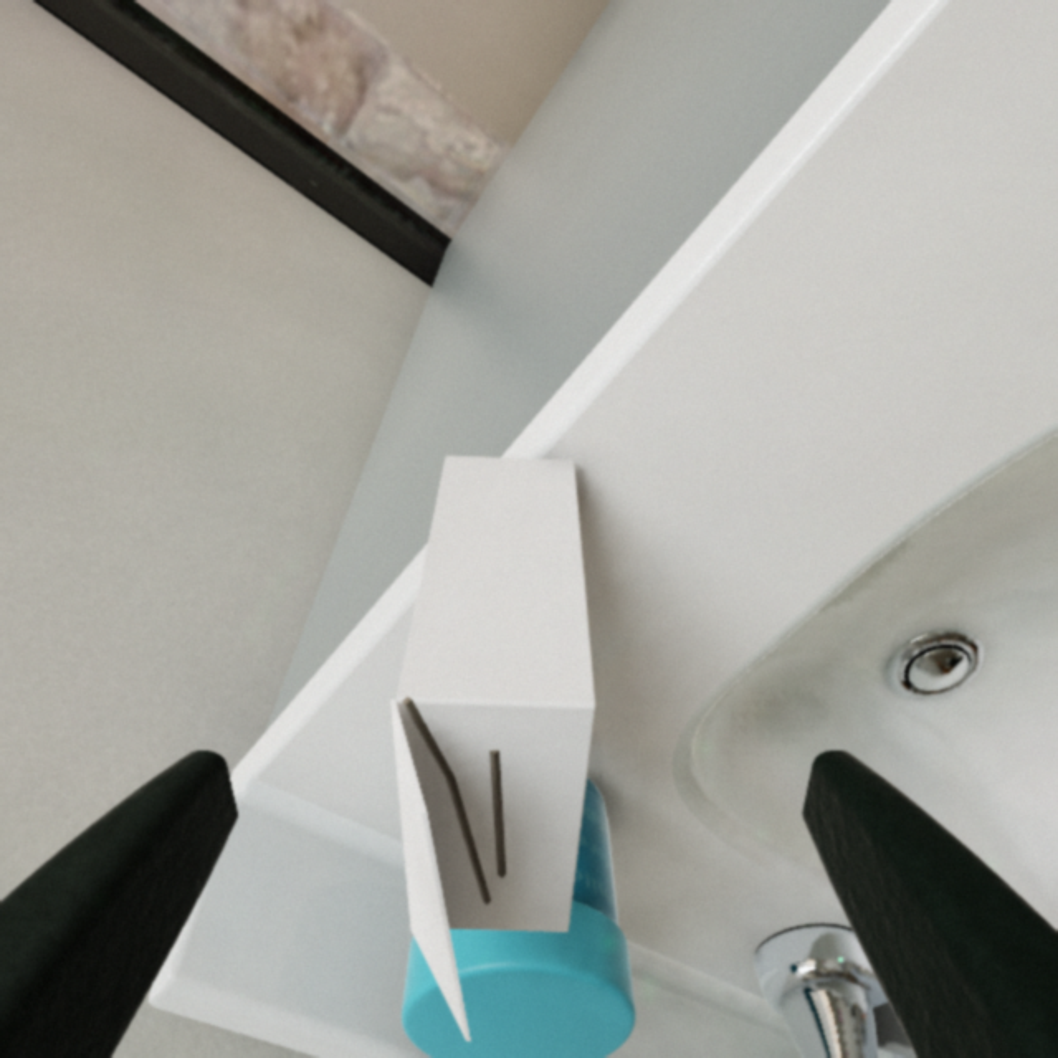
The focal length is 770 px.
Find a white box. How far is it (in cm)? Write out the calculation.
Pixel: (488, 561)
Edge pixels: (492, 458), (492, 930)
Size in pixels = 930 - 458 = 472 px
Real size ≈ 11.0 cm
Distance = focal length × real size / size in pixels = 770 × 11.0 / 472 = 17.9 cm
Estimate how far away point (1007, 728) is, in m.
0.451
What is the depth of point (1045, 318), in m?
0.184
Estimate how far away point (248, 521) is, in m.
0.422
